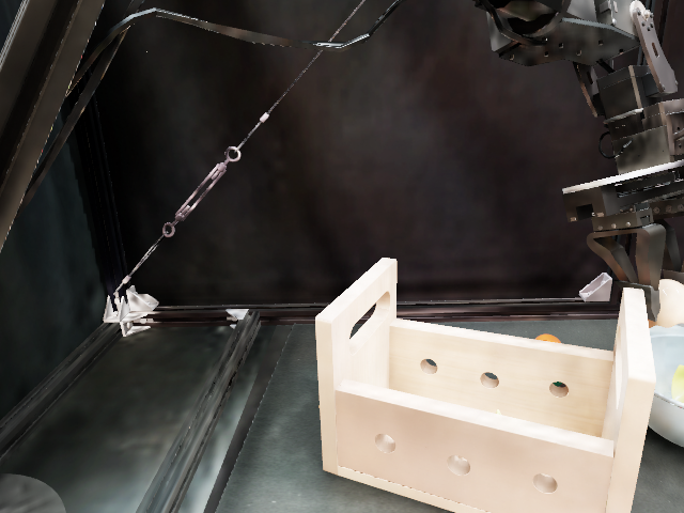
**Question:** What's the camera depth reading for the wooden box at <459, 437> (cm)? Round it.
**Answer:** 33

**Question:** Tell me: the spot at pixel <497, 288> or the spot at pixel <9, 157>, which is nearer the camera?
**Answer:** spot at pixel <9, 157>

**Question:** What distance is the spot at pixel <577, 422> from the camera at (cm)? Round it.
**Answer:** 40

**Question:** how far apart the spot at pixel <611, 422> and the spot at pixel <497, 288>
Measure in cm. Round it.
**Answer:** 30

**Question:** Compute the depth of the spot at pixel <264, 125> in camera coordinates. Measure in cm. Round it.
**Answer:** 57

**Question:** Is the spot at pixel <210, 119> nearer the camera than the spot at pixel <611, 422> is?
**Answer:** nope

